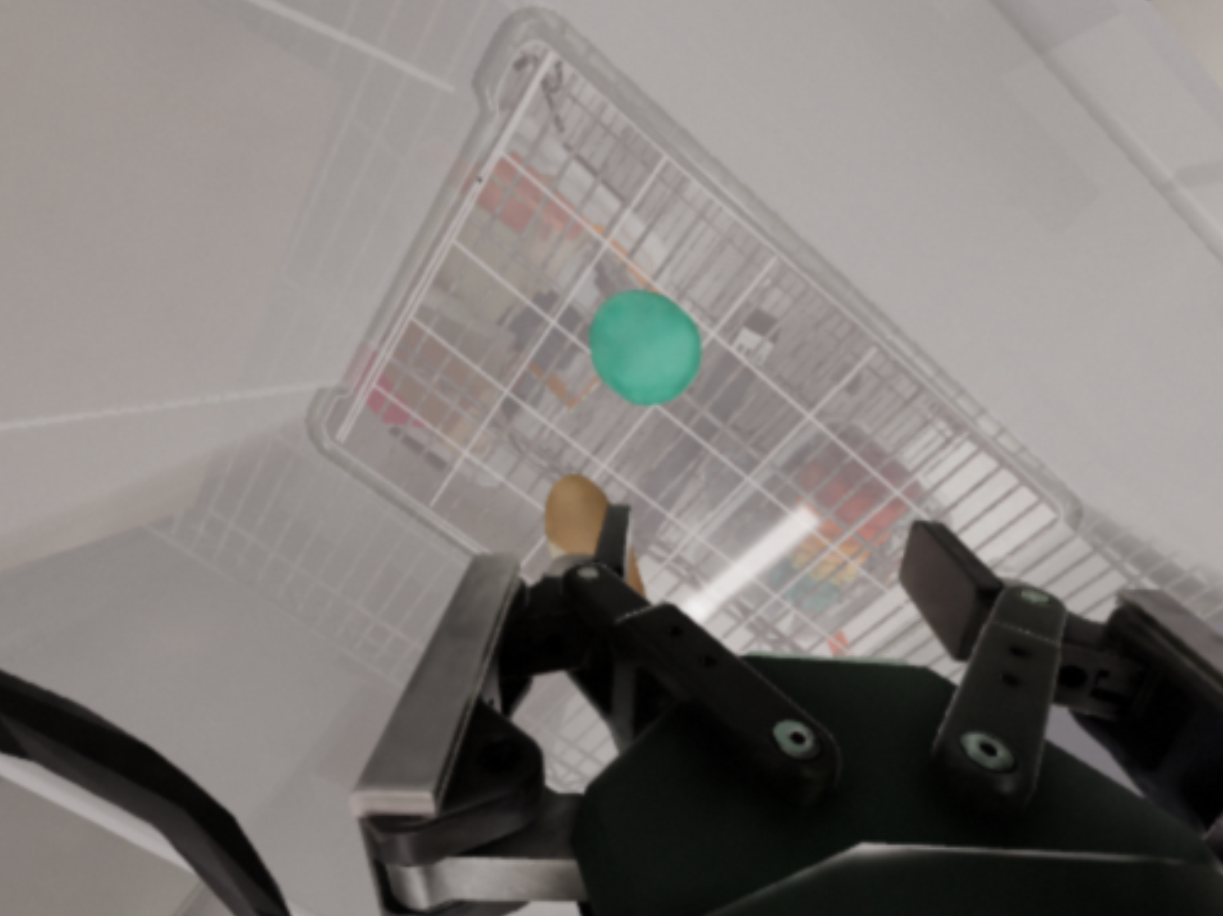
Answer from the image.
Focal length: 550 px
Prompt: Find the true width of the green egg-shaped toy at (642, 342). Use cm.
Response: 7.0cm

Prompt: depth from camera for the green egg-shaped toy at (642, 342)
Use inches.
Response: 11.8in

